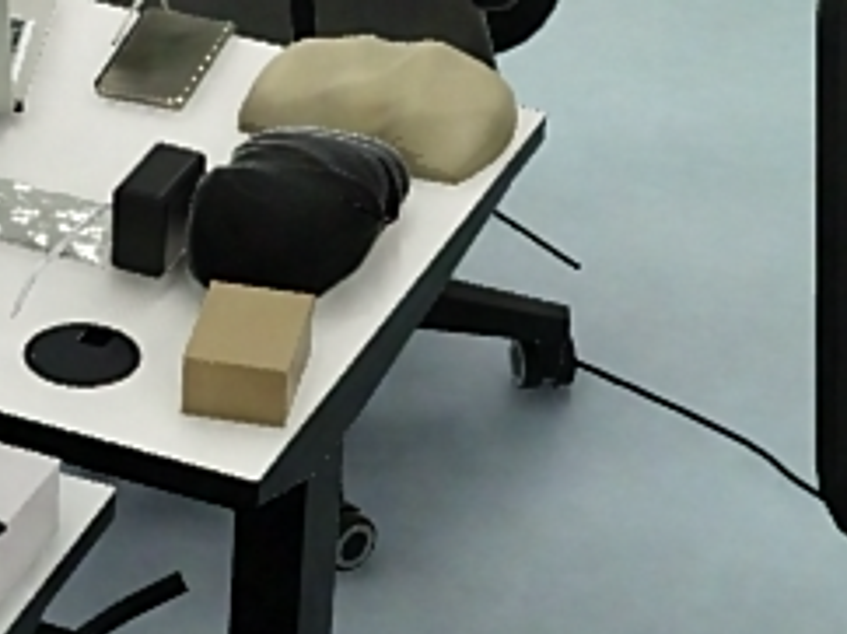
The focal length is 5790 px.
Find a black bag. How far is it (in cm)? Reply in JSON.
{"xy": [250, 208], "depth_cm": 446.2}
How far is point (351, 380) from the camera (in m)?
4.448
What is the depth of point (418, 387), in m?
5.842
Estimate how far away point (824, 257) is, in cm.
456.2
